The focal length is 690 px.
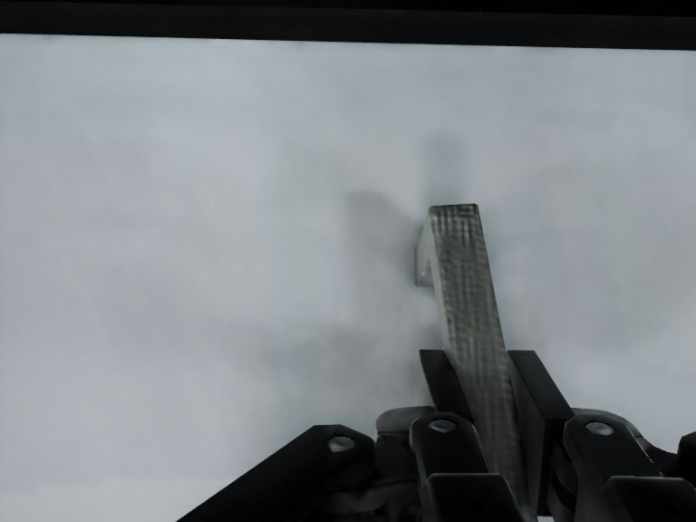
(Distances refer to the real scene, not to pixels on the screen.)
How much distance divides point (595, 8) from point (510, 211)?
320 mm

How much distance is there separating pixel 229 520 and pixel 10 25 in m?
0.201

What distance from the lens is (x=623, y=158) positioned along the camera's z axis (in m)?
0.212

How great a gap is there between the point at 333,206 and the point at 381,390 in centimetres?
5.6

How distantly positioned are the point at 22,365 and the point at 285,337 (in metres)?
0.071

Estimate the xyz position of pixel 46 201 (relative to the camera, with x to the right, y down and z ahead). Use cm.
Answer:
(-8.9, -1.7, 20.3)

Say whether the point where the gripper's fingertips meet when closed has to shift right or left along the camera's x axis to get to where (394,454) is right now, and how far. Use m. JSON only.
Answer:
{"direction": "left", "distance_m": 0.023}

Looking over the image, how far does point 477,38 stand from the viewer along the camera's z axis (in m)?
0.233

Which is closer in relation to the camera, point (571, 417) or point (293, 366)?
point (571, 417)

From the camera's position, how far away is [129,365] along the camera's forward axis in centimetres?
18.5

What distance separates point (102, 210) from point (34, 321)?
0.037m

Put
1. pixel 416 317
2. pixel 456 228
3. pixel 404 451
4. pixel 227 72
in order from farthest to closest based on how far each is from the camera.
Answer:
pixel 227 72 → pixel 416 317 → pixel 456 228 → pixel 404 451

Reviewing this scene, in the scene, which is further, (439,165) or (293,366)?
(439,165)

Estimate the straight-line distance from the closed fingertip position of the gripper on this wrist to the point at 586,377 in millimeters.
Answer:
36

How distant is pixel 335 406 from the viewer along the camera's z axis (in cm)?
18.2

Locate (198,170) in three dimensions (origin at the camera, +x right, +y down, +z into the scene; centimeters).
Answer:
(-4.5, -2.7, 20.8)

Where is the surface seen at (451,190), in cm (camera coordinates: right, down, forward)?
(3.1, -2.1, 20.7)

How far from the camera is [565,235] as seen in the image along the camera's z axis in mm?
202

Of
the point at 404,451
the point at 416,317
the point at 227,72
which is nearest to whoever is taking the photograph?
the point at 404,451

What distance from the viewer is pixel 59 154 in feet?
0.685

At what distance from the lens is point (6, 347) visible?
0.186m

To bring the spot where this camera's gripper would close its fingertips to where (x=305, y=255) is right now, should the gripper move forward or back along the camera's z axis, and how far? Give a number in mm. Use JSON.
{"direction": "forward", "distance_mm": 27}

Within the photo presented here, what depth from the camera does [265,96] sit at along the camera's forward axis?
0.716 ft

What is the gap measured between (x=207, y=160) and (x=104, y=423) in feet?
0.266

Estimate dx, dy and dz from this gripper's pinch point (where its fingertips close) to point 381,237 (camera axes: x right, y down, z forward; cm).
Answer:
(-2.1, -3.8, 3.0)

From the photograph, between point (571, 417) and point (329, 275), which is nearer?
point (571, 417)

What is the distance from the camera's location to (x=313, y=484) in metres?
0.107
